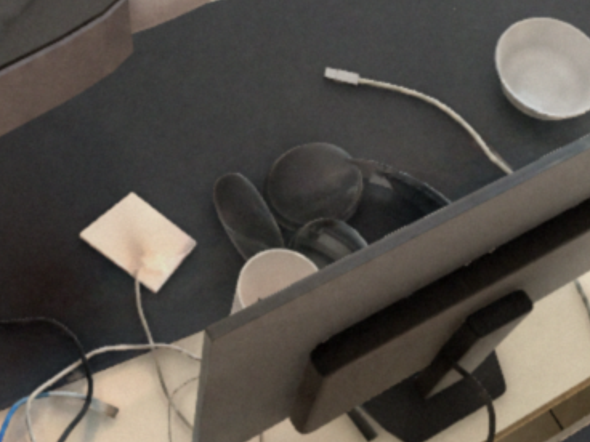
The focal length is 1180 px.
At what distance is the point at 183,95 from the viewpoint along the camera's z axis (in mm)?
1220

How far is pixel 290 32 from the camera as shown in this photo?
1274 millimetres

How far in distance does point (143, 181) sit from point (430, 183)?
0.29m

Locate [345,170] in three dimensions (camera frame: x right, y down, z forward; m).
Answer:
(0.050, -0.050, 1.163)

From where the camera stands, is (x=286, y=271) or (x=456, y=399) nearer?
(x=286, y=271)

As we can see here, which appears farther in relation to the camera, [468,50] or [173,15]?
[468,50]

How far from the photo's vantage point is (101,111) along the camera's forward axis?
1198mm

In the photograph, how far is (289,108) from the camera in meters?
1.23

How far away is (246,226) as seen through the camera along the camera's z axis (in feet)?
3.71

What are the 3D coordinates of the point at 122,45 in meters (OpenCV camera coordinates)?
(-0.118, -0.120, 0.813)

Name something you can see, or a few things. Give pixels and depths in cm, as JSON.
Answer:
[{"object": "white cable", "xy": [334, 72], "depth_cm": 125.4}, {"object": "black monitor", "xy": [391, 357], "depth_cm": 94.7}, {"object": "power cord", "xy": [462, 372], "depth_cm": 99.4}, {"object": "white rectangular slab", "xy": [145, 231], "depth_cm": 114.3}, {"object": "white bowl", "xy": [573, 72], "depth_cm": 128.9}]

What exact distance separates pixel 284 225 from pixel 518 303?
280mm

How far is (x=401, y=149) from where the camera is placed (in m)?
1.23

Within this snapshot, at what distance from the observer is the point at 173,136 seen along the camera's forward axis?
1198mm

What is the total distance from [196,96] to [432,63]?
0.865ft

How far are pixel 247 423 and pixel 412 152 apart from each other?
15.21 inches

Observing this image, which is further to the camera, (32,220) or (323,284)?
(32,220)

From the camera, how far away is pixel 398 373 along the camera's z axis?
3.337 ft
